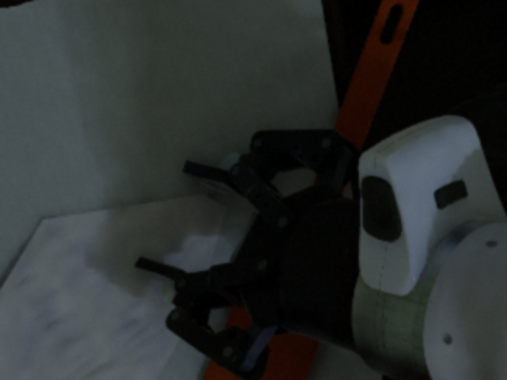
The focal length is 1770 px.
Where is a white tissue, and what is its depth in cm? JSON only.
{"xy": [60, 306], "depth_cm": 102.8}
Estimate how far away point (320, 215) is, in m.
0.90
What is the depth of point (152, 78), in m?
1.04
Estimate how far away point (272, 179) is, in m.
1.03
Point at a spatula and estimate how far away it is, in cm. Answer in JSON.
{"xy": [364, 87], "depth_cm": 103.3}
